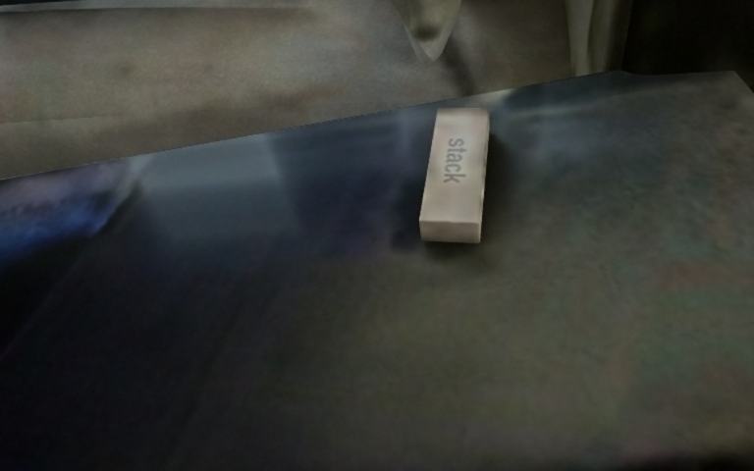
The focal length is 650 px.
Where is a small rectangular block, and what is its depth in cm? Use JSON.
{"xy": [457, 191], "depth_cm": 28.6}
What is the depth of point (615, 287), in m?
0.26
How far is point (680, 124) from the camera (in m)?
0.32
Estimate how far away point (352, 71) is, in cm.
49.6
